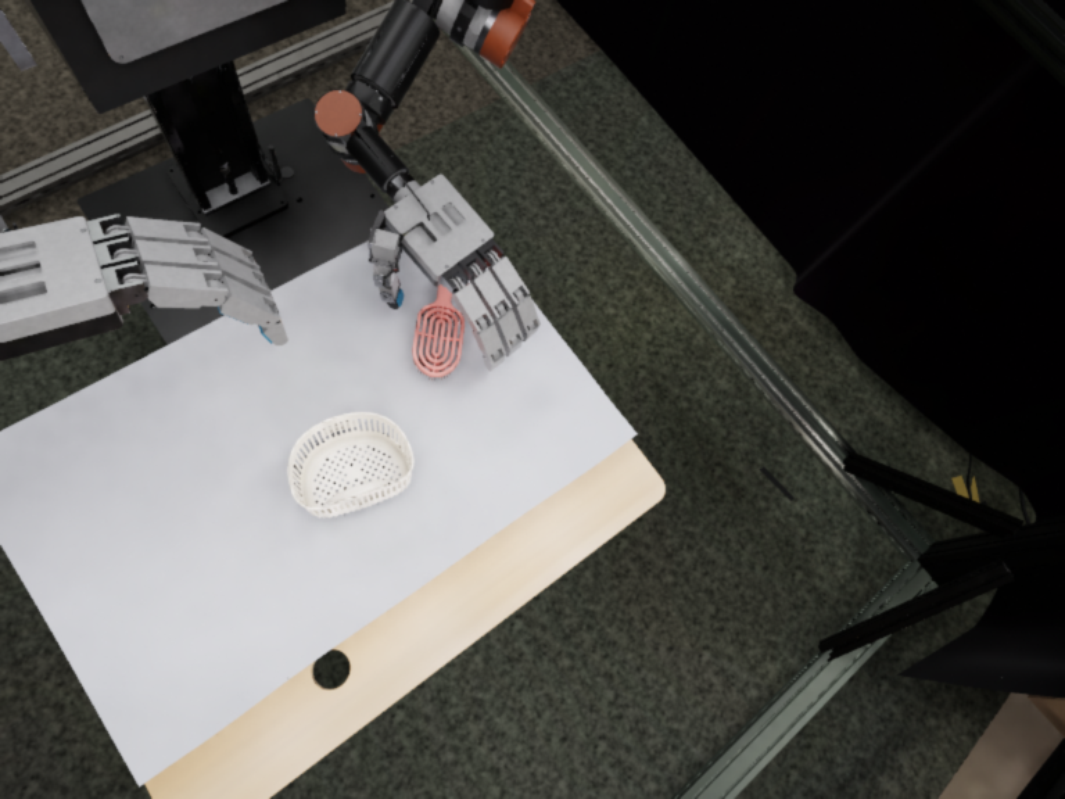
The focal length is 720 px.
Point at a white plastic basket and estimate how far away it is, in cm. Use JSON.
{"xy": [321, 451], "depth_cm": 103.4}
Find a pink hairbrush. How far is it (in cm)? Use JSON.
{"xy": [447, 303], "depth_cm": 111.7}
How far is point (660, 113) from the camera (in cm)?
210.3
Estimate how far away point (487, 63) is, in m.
2.119
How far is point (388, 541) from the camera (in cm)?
101.7
